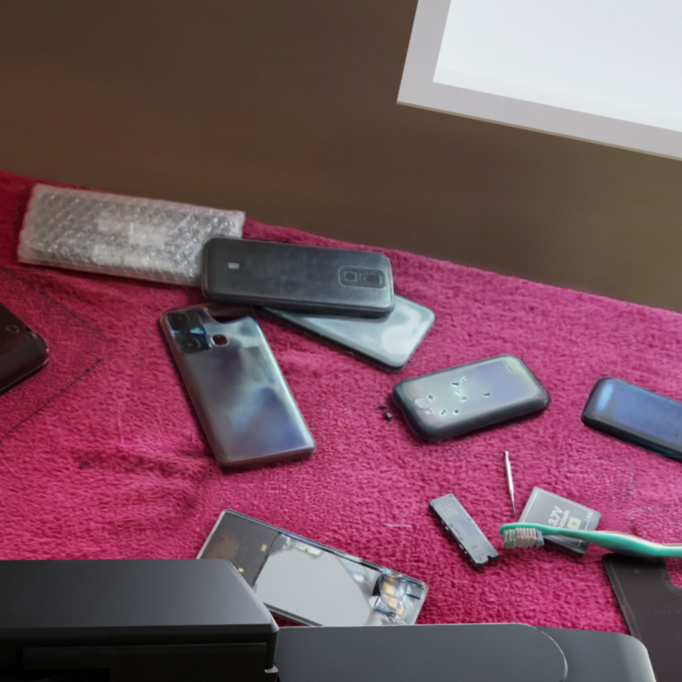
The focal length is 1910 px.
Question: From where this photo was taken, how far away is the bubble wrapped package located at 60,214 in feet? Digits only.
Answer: 5.1

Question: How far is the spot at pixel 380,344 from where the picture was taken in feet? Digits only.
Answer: 4.9

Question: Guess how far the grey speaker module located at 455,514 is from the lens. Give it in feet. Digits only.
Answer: 4.5

